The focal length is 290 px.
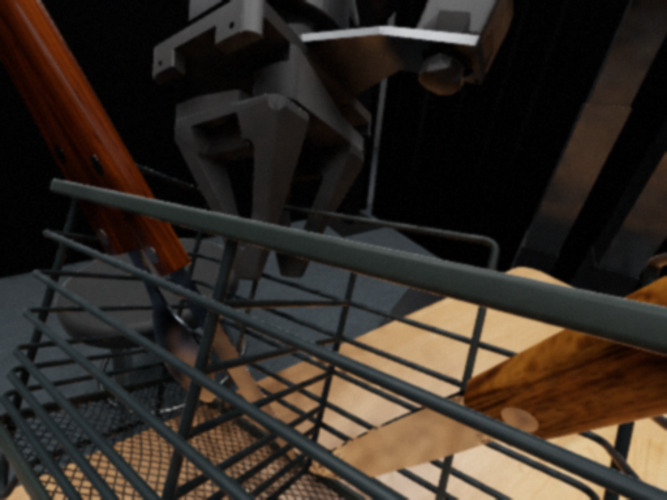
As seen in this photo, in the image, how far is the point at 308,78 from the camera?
124mm

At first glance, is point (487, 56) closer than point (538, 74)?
Yes

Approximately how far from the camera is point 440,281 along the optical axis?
4.4 centimetres

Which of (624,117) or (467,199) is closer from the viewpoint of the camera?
(624,117)

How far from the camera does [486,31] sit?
9.9cm

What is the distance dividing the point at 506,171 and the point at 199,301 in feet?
4.615

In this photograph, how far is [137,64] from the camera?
1169 mm

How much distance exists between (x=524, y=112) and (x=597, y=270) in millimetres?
946

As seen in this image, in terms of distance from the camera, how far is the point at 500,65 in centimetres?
115.1

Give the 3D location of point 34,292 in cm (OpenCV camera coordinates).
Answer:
(-121.6, 17.2, 119.6)

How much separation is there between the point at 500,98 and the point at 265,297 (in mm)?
1241

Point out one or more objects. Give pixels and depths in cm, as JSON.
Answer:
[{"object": "black wire utensil basket", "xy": [624, 323], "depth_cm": 3.4}, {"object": "brown handled utensil", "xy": [84, 124], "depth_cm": 9.4}]

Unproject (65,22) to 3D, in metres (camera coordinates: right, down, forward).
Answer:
(-0.933, -0.792, 1.025)

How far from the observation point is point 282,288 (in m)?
1.303

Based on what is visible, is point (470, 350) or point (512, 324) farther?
point (512, 324)

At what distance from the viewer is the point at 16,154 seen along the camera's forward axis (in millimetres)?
1084

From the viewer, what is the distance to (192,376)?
67 millimetres

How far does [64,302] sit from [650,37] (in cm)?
93.3
